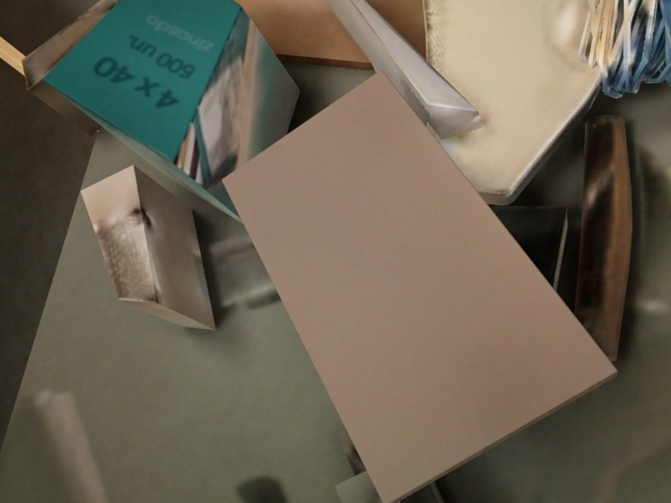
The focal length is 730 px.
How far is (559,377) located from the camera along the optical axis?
319 millimetres

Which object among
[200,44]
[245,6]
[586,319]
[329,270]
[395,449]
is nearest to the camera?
[395,449]

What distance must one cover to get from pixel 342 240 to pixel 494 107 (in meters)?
0.12

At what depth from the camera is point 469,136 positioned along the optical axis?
413mm

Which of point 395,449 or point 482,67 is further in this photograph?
point 482,67

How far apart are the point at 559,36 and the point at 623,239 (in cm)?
12.1

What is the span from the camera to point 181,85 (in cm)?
41.8

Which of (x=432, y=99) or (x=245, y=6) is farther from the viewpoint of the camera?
(x=245, y=6)

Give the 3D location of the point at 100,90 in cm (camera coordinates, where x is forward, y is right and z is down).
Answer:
(41.5, -13.4, -9.2)

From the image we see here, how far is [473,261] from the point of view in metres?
0.35

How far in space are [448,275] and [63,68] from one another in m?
0.25

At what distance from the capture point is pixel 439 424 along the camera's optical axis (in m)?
0.33

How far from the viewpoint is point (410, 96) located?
1.387 ft

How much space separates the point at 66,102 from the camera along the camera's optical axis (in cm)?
53.6

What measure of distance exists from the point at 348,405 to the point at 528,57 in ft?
0.73

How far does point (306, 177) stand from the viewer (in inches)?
15.25

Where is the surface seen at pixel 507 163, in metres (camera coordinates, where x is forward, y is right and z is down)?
(0.401, 0.095, -0.048)
